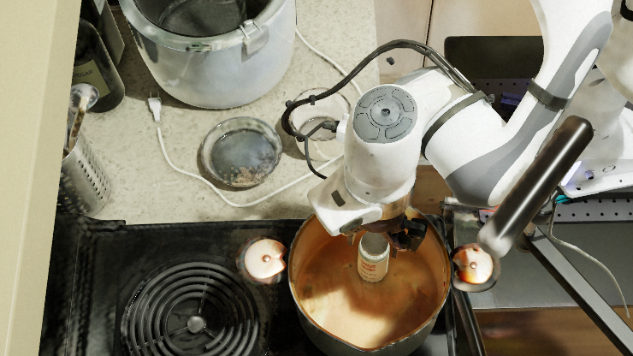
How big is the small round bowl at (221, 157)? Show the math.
Actual size ≈ 13.5 cm
Edges: (201, 151), (282, 151)
Apparent size = 282 - 201 = 81 px
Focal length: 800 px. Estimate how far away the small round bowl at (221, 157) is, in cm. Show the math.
Depth = focal length × actual size / apparent size = 800 × 13.5 / 81 = 133.3 cm
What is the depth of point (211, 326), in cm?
121.2
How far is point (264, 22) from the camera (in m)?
1.25
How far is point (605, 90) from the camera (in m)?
1.21
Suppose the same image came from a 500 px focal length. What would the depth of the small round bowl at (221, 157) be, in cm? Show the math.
Depth = focal length × actual size / apparent size = 500 × 13.5 / 81 = 83.3 cm
